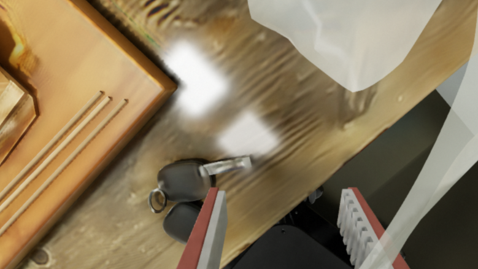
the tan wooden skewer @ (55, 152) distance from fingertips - 12.2cm.
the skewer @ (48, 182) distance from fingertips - 12.7cm.
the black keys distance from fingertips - 6.9cm.
